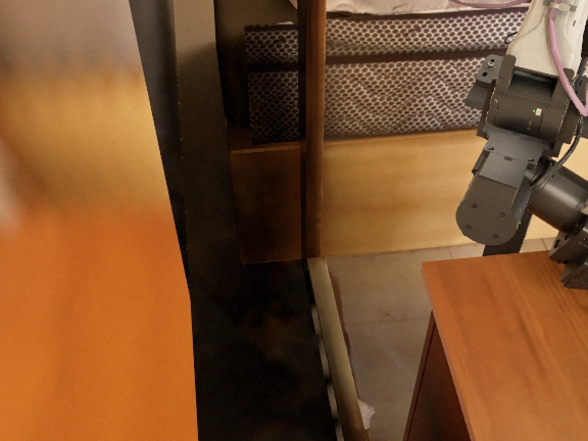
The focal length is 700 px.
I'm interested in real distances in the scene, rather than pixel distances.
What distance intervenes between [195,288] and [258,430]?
1.268ft

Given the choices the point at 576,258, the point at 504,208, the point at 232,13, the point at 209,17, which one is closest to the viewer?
the point at 504,208

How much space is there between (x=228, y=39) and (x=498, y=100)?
2.412 ft

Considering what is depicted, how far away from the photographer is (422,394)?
902 mm

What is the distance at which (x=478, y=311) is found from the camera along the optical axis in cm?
74.8

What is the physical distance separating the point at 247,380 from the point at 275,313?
0.579ft

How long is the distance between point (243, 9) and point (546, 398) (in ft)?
3.104

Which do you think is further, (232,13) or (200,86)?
(200,86)

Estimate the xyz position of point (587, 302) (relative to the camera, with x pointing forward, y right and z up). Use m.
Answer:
(0.755, 0.312, -0.088)

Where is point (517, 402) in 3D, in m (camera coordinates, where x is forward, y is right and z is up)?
(0.676, 0.213, -0.174)

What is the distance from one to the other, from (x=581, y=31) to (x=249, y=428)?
3.313 ft

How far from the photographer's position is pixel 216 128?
2.012 meters

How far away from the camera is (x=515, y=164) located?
657 millimetres

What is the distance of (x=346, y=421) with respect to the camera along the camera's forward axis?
128.2cm

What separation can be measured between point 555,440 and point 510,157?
0.866 ft

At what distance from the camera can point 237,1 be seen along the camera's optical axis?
1.367 metres

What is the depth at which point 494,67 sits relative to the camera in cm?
99.2

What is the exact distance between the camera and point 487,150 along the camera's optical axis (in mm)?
673

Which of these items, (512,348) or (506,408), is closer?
(506,408)

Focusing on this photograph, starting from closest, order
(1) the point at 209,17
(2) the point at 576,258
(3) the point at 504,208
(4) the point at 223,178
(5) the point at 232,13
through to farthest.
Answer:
1. (3) the point at 504,208
2. (2) the point at 576,258
3. (5) the point at 232,13
4. (4) the point at 223,178
5. (1) the point at 209,17

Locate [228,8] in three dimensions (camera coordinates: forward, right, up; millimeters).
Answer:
(1350, -128, 411)

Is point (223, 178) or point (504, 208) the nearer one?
point (504, 208)

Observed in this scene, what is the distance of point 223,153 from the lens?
1936 millimetres
